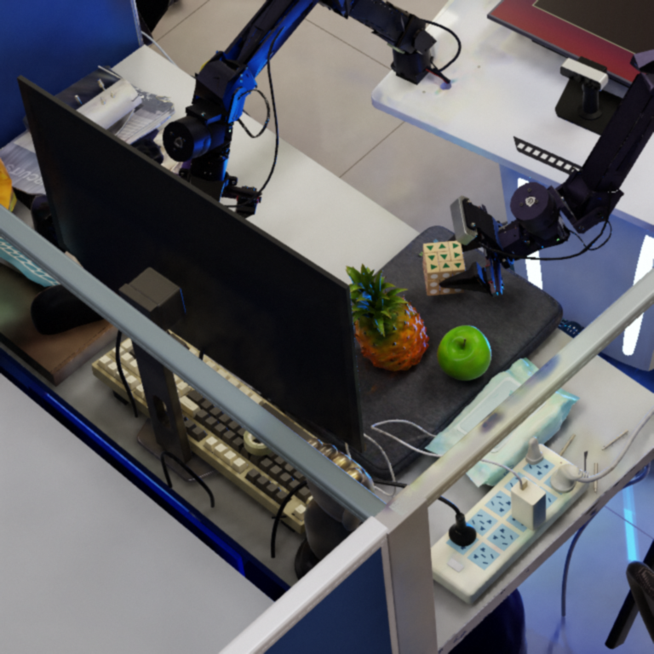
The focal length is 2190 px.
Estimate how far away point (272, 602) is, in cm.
309.3
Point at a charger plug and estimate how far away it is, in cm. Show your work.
Pixel: (529, 505)
Edges: (510, 504), (545, 504)
Size in the image = 545 - 510 = 35 px
Actual size ≈ 5.0 cm
Depth = focal length × actual size / size in the image = 2190 × 5.0 / 35 = 312.9 cm
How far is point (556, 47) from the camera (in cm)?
365.1
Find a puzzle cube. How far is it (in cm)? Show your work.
Pixel: (445, 265)
Edges: (441, 241), (446, 293)
Size in the image = √((446 - 441)² + (293 - 241)²) = 52 px
Actual size ≈ 7.9 cm
Depth = focal length × actual size / size in the image = 2190 × 7.9 / 52 = 332.7 cm
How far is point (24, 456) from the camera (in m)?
3.282
